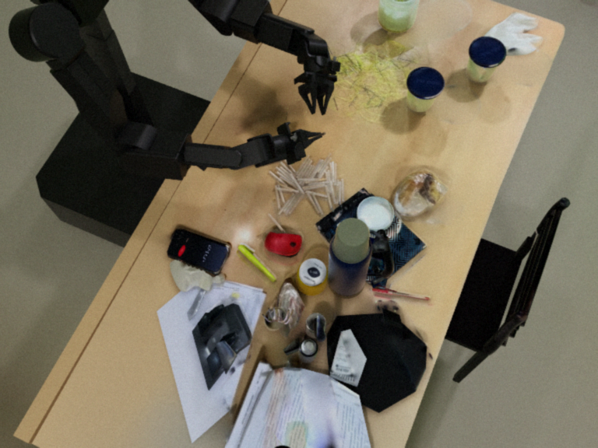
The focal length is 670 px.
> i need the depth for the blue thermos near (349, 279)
5.1 feet.
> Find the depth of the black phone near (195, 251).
5.8 feet.
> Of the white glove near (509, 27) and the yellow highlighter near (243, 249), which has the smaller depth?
The yellow highlighter.
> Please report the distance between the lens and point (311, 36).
6.0 feet.
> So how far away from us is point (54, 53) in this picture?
4.9 feet.
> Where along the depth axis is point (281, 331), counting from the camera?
5.4 feet.
